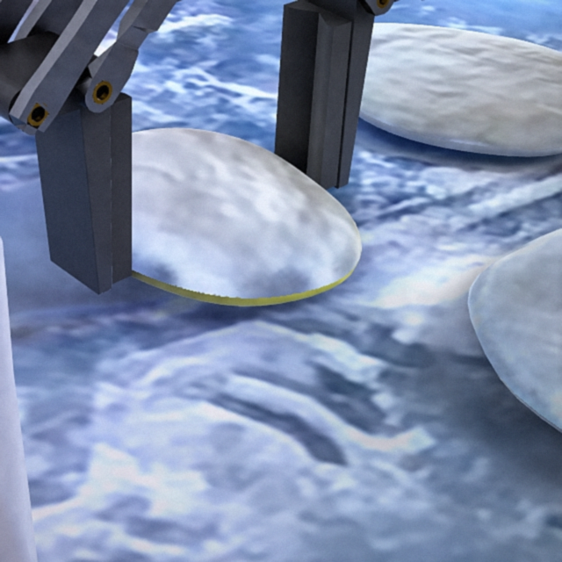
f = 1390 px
Distance, pixel column 456, row 176 to the white dough at column 251, row 225? 0.100 metres
Am I right that pixel column 130, row 494 is closer to the camera than the white dough at column 251, row 225, or not? yes
How far from the camera would you say pixel column 317, row 45 is? 0.418 metres
What distance is pixel column 241, row 185 from the camera at? 0.412 metres
Give me the range from the camera to pixel column 178, row 241. 0.390 metres
